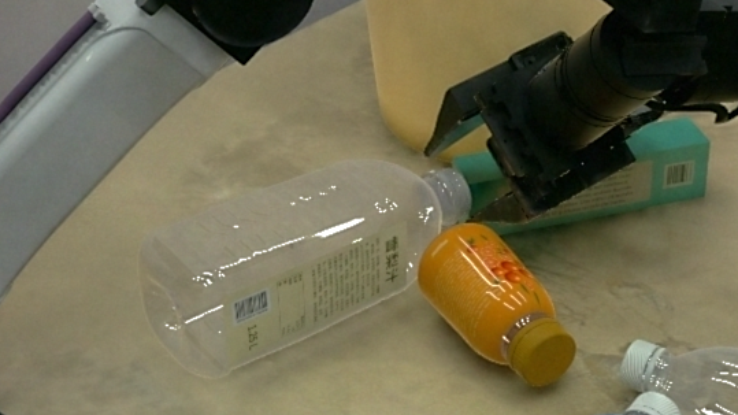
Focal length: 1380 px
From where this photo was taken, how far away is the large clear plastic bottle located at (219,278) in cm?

84.0

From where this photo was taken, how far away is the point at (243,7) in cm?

67.1

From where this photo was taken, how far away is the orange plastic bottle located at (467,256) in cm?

87.0

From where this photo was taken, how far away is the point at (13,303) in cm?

96.2

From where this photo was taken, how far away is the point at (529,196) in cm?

89.6

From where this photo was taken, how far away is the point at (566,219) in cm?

100.5

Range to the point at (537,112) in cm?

87.8

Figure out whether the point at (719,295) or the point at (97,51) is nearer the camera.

point at (97,51)

